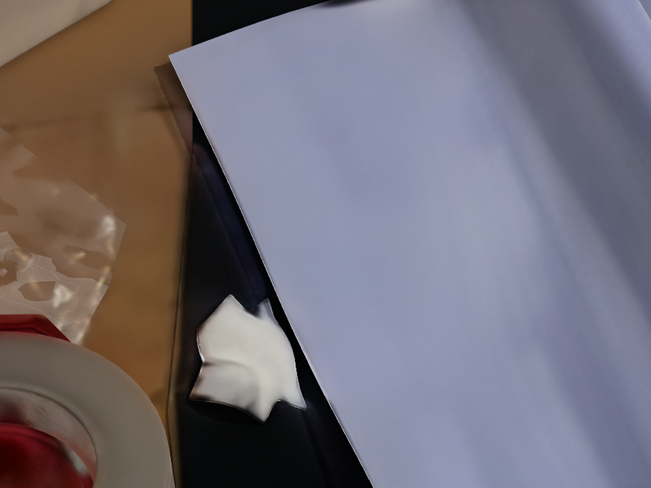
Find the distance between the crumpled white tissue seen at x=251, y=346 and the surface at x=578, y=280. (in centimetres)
12.6 centimeters
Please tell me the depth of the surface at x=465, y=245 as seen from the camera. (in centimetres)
116.5 centimeters
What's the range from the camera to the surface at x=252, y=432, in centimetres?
111.9 centimeters
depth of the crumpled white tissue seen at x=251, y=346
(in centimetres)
113.0 centimeters
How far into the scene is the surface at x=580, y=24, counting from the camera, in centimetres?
118.3 centimeters
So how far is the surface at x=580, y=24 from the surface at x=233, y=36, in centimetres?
14.5 centimeters
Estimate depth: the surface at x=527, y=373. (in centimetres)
112.7 centimeters
